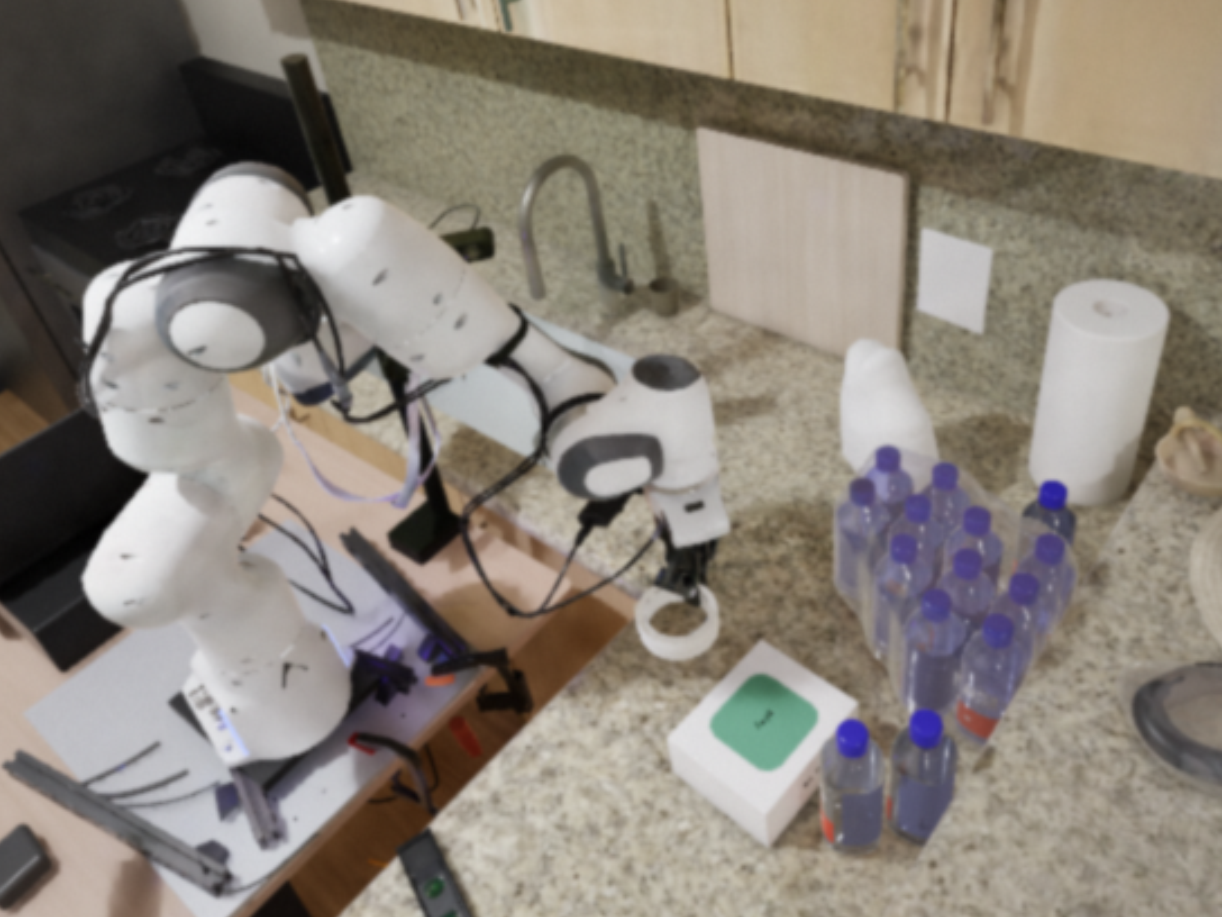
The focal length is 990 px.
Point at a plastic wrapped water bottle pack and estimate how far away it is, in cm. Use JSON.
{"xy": [958, 572], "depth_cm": 106.3}
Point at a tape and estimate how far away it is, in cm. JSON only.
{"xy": [652, 637], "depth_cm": 116.0}
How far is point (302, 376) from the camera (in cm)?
126.6
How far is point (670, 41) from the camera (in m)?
1.204
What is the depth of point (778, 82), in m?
1.131
